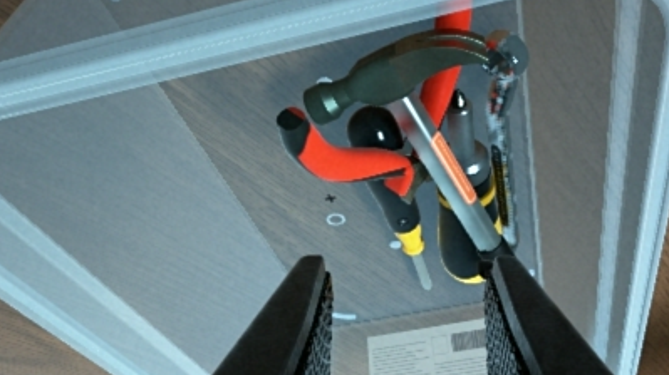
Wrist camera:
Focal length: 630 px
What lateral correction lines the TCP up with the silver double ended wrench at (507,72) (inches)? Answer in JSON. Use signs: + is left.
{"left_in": -1.6}
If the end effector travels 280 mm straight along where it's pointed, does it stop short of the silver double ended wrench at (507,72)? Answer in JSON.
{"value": false}
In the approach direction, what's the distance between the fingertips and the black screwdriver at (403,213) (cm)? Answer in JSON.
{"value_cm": 15.8}
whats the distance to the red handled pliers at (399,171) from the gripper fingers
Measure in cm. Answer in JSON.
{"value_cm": 15.6}
